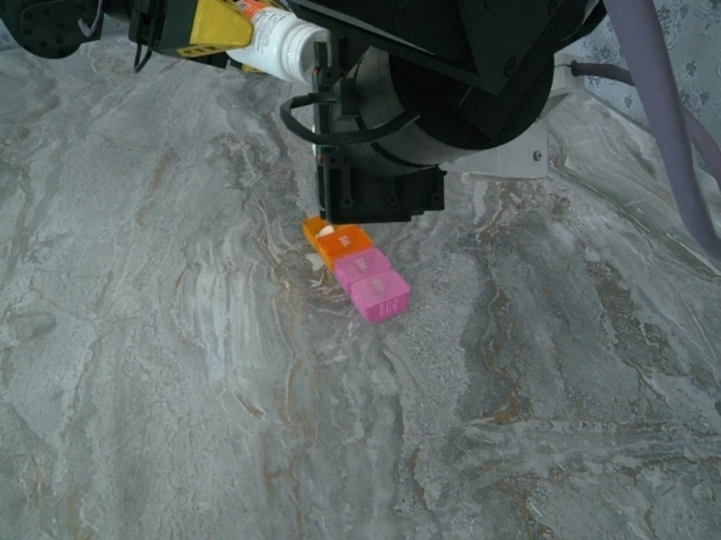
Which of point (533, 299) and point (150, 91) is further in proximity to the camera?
point (150, 91)

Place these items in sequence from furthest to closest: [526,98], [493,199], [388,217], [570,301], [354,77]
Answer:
[493,199] → [570,301] → [388,217] → [354,77] → [526,98]

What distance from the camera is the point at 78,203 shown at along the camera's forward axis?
1.816ft

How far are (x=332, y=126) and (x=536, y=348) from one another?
24.3cm

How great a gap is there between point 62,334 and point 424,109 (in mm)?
360

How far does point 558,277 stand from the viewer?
495mm

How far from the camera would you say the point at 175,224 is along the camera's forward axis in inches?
21.06

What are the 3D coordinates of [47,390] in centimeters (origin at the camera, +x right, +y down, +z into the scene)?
(-21.1, 8.1, 40.7)

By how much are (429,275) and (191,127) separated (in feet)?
1.076

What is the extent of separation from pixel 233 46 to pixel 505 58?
0.972 ft

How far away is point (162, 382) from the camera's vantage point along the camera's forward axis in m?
0.413

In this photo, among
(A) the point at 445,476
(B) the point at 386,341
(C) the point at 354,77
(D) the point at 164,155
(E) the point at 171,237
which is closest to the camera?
(C) the point at 354,77

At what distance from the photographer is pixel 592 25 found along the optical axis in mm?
244

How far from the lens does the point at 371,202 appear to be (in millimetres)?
299

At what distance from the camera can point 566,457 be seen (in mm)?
378

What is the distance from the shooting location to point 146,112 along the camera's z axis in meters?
0.673

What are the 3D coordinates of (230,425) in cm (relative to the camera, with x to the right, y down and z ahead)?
(-8.4, 10.0, 39.1)

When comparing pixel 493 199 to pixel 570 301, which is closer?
pixel 570 301

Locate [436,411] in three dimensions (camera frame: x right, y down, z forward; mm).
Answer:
(50, 94, 401)

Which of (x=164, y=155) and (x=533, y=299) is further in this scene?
(x=164, y=155)

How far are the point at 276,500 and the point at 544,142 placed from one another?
0.833ft

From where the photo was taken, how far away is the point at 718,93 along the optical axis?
58.2 cm

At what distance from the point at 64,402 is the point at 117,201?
22.0 centimetres
